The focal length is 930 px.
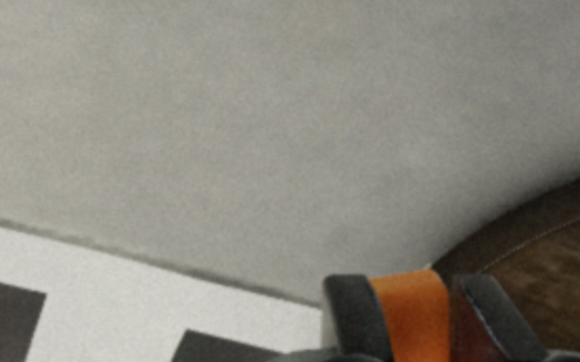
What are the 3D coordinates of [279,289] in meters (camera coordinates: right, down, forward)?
(-0.003, 0.030, 0.259)

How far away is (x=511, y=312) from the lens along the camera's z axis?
151 millimetres

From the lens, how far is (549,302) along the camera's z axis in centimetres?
24.7

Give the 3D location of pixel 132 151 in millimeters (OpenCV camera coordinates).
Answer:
(-39, -7, 229)

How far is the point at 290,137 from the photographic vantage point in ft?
0.755

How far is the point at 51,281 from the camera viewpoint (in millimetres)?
248

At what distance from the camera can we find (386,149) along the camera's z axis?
235 mm

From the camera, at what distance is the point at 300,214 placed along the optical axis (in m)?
0.244

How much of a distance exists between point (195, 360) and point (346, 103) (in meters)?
0.093

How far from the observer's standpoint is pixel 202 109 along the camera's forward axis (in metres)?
0.223

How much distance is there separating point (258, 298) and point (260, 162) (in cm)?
4.4

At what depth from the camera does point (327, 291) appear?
0.526 feet

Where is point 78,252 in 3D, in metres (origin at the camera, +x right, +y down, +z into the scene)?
(-0.056, 0.019, 0.242)

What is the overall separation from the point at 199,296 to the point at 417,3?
98 millimetres

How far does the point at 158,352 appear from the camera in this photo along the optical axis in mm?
267
